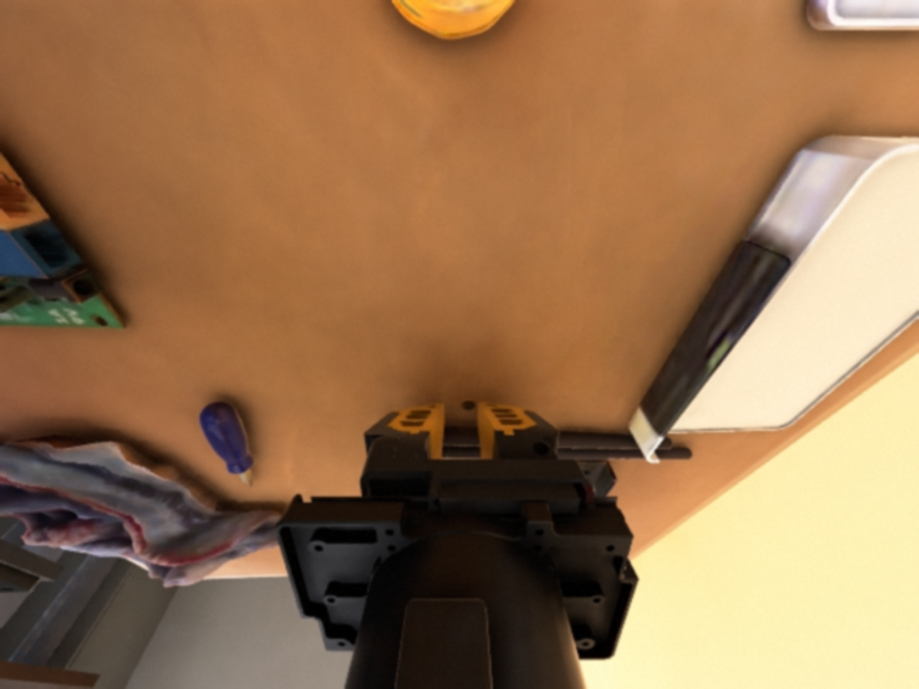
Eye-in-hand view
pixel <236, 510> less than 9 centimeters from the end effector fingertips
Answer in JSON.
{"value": false}
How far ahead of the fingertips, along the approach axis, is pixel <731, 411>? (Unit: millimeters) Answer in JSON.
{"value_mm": 17}
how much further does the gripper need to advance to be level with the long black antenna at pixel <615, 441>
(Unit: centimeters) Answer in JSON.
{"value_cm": 1.4}
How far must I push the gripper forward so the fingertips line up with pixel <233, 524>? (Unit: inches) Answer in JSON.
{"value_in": 0.7}
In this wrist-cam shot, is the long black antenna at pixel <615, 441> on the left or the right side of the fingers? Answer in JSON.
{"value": "right"}
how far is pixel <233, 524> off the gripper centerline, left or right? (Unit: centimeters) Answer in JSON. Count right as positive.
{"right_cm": -18.0}
